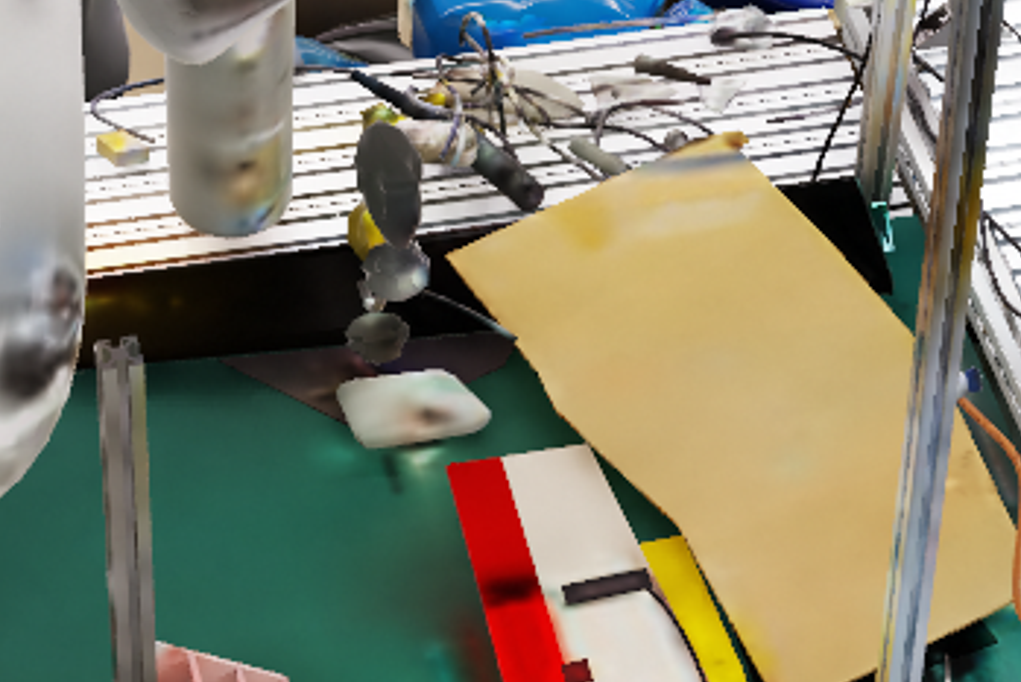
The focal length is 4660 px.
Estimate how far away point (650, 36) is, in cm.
455.0
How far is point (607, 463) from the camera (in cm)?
416.7
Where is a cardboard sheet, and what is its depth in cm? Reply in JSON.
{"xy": [653, 308], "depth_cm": 423.1}
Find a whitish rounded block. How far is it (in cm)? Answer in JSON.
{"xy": [431, 414], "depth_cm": 414.9}
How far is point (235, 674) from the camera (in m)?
3.861
